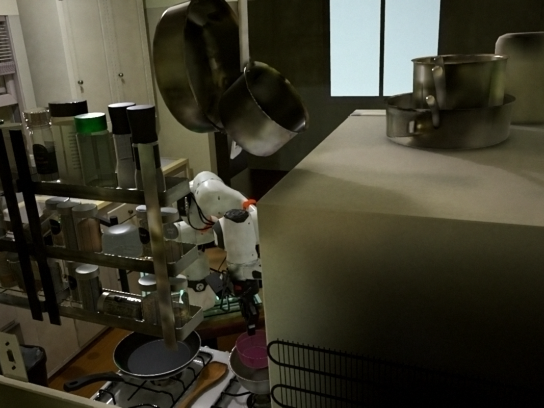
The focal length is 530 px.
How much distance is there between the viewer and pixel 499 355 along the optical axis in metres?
0.772

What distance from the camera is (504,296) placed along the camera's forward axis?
2.420 feet

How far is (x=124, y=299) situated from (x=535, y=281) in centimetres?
67.6

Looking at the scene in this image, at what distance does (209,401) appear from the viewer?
1463mm

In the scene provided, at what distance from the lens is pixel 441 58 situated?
857mm

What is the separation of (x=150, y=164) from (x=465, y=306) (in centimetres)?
51.3

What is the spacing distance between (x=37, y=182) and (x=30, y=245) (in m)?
0.136

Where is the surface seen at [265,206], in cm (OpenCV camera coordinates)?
(-1.1, 0.4, 82.6)

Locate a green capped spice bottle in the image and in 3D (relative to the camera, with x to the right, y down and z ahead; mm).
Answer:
[89, 141], at (-298, -103, 848)

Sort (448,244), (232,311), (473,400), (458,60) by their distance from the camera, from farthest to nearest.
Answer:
(232,311)
(458,60)
(473,400)
(448,244)

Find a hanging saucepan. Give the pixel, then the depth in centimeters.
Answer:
[279, 107], 103.4 centimeters

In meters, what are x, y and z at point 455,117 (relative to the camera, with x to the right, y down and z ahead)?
(0.346, -0.164, 1.006)

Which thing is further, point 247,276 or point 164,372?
point 164,372

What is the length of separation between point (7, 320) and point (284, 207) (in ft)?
7.768

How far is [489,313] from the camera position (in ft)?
2.477

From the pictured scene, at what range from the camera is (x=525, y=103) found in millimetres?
1169

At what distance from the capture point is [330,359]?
87.2cm

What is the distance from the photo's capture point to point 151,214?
2.758 ft

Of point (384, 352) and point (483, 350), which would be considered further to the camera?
point (384, 352)
